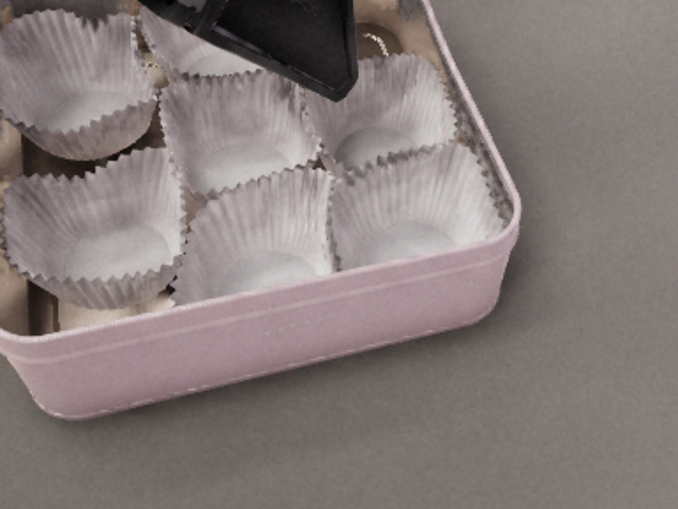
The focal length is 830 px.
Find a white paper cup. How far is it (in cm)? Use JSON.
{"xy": [80, 214], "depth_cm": 32.9}
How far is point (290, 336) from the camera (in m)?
0.293
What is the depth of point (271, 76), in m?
0.354
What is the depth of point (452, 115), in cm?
34.5
